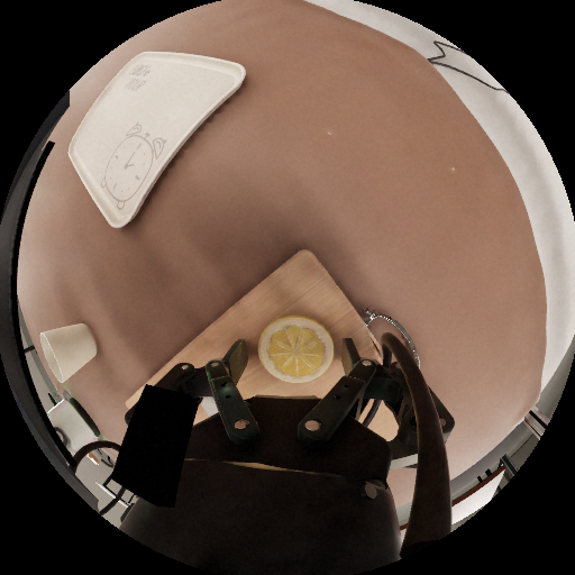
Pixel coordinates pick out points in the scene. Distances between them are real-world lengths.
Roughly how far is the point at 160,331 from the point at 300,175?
20.6cm

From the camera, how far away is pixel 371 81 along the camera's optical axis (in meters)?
0.118

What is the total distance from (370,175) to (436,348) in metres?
0.177

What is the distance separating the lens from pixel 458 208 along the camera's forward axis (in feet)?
0.446

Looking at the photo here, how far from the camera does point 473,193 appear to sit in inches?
5.11

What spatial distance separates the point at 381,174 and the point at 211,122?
0.166 metres

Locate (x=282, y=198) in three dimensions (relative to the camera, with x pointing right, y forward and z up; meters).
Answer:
(-0.004, 0.152, 0.071)

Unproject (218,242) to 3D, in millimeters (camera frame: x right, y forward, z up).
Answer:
(-59, 163, 39)

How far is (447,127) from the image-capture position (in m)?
0.118

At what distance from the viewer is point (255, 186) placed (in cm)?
15.2

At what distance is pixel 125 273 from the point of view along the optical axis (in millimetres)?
178

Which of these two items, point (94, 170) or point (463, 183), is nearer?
point (463, 183)

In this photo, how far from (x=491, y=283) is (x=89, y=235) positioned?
0.501m

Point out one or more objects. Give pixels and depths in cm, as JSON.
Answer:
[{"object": "white tray", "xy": [154, 117], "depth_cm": 13.8}, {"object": "white cup", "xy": [82, 347], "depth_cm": 17.3}]

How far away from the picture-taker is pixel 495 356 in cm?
15.6

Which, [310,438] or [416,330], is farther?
[416,330]

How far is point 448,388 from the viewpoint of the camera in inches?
6.64

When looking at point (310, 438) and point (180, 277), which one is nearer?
point (310, 438)
